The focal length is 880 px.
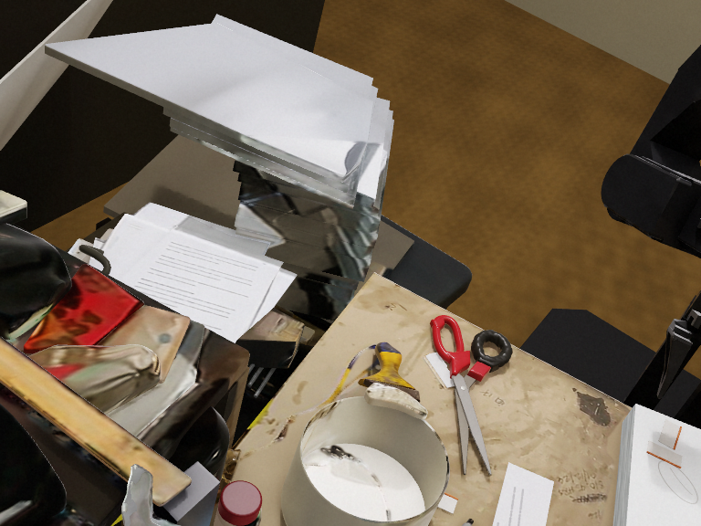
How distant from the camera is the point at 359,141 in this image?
131.4cm

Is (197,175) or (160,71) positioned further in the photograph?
(197,175)

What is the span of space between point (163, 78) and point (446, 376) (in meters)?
0.631

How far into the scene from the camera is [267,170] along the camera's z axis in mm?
1284

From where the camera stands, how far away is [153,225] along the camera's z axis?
1.336 m

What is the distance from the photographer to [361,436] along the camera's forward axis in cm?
93.8

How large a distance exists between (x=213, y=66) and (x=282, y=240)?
0.295m

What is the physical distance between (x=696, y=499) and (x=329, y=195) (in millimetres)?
625

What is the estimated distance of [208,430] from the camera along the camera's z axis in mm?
766

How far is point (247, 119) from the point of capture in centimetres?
128.9

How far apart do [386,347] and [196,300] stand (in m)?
0.307

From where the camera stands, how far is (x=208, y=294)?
1.219 m

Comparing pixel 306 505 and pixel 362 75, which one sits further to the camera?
pixel 362 75

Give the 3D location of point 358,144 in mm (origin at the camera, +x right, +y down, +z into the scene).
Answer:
(12, -176, 1306)

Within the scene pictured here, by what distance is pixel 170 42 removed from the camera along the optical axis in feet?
4.585

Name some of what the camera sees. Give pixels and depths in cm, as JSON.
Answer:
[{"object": "paintbrush", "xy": [382, 383], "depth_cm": 93.6}, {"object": "scissors", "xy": [464, 383], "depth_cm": 104.0}, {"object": "long white paper strip", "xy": [516, 509], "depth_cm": 93.2}, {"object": "white paper scrap", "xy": [438, 363], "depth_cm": 106.4}]

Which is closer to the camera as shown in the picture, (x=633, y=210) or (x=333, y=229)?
(x=633, y=210)

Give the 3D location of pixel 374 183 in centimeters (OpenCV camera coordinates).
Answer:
(3.7, -12.1, 133.1)
